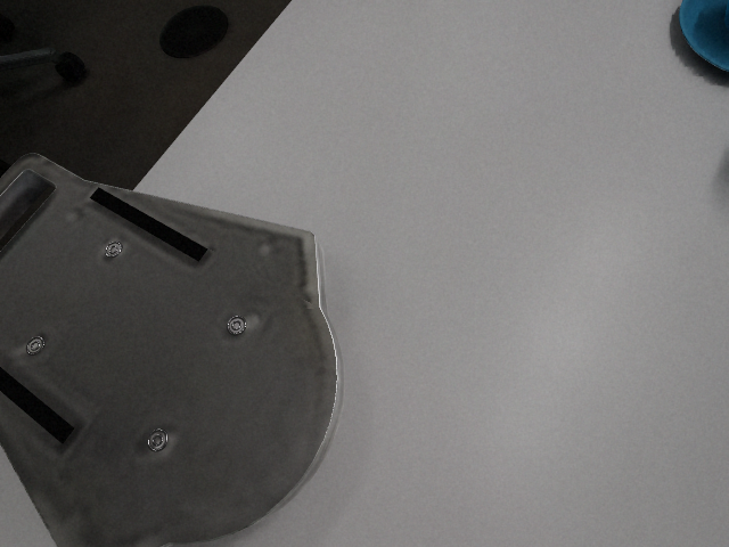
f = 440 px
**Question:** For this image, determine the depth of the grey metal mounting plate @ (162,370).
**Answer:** 23.1 cm

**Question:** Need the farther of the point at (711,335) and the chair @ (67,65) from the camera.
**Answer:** The chair @ (67,65)

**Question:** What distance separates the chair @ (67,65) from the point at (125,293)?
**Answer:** 138.6 cm

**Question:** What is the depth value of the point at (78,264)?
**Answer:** 26.3 cm

